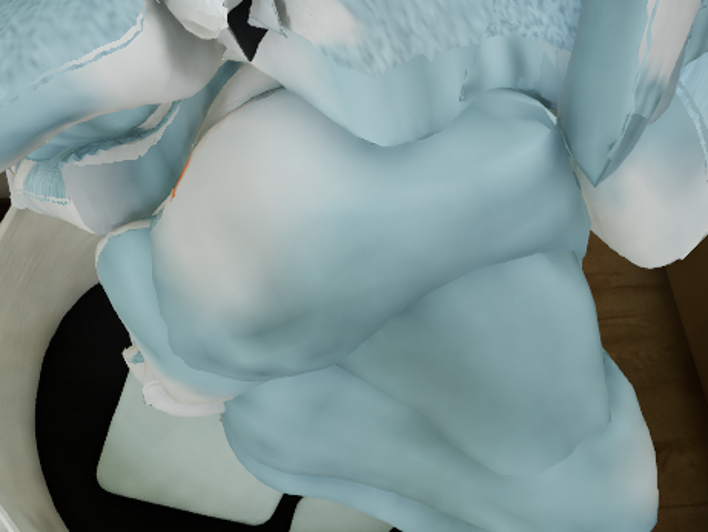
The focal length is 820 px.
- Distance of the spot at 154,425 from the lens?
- 634 mm
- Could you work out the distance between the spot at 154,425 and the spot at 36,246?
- 162 mm
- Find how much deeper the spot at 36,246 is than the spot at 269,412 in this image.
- 238 mm
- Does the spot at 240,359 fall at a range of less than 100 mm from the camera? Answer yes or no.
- No
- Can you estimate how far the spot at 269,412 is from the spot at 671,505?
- 1123 mm
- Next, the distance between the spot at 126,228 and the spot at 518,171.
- 172 mm
